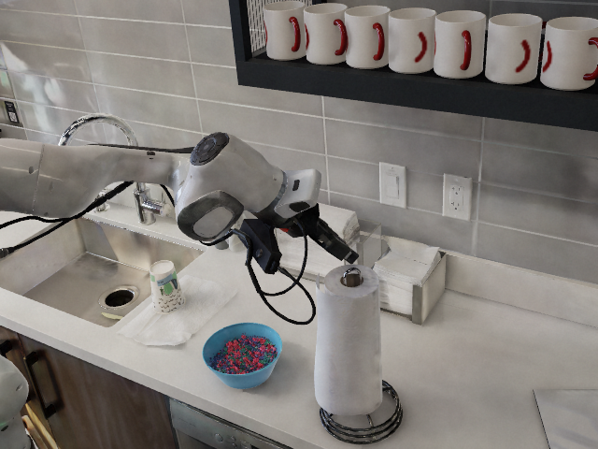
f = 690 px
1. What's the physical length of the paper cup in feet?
0.4
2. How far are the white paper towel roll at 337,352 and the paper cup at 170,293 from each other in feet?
2.0
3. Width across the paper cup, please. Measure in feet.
0.2
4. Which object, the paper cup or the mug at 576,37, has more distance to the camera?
paper cup
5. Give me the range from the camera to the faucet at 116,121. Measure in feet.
6.4
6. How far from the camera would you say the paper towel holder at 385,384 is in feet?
4.7
